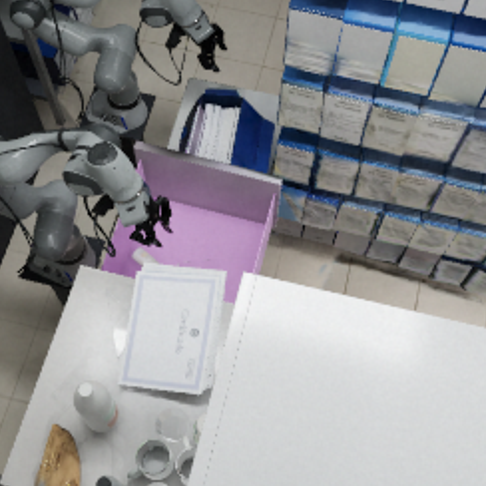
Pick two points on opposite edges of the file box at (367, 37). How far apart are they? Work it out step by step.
True size ≈ 12.9 cm
Opposite edges: (341, 32), (390, 43)
Size in the image = √((390 − 341)² + (43 − 32)²) = 50 px
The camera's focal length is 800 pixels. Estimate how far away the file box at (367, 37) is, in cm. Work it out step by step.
Distance = focal length × true size ÷ size in the image = 800 × 12.9 ÷ 50 = 206.4 cm
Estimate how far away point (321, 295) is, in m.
1.373
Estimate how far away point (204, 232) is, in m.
2.480
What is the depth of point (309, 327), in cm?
134.8
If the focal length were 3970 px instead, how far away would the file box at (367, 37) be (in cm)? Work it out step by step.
Distance = focal length × true size ÷ size in the image = 3970 × 12.9 ÷ 50 = 1024.3 cm
